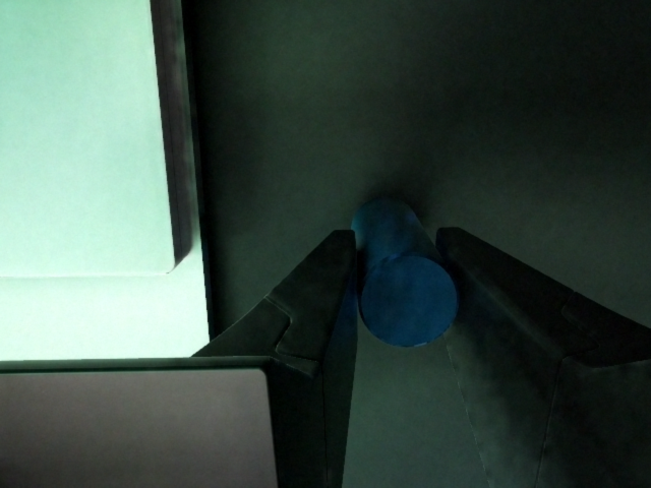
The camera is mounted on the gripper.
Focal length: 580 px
Is pixel (174, 197) nearer than 0.064 metres to the camera or not? Answer yes or no.
=> No.
Is the blue cylinder @ (398, 286) nearer than 0.21 metres to the camera or not? Answer yes or no.
=> Yes.
Is pixel (351, 332) nearer than 0.047 metres to the camera or not? Answer yes or no.
=> No.
Is pixel (526, 245) nearer than 0.064 metres to the camera or not? Answer yes or no.
=> No.
Is pixel (543, 92) nearer than 0.08 metres to the camera or not? Answer yes or no.
=> No.
Is pixel (234, 226) nearer than 0.06 metres to the camera or not? Answer yes or no.
=> No.
How far into the scene is pixel (437, 368), counting from the camera in meters?
=> The depth is 0.148 metres.
